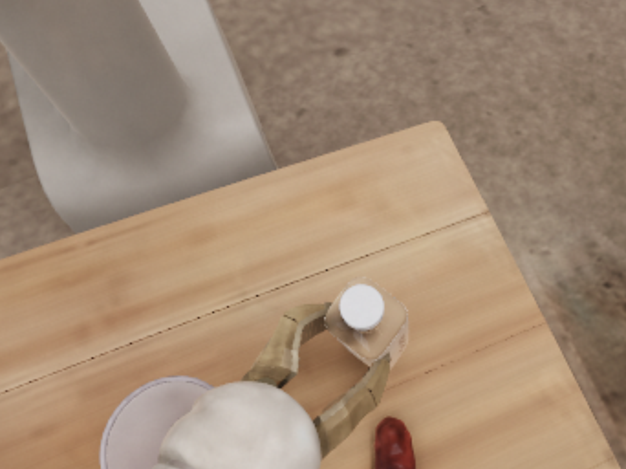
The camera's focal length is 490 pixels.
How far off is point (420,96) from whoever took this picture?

1212 millimeters

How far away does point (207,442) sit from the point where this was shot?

289 millimeters

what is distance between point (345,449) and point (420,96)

943 millimeters

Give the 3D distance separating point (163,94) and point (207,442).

607 millimeters

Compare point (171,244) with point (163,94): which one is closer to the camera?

Point (171,244)

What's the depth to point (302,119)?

1221 millimeters

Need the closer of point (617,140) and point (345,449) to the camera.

Point (345,449)

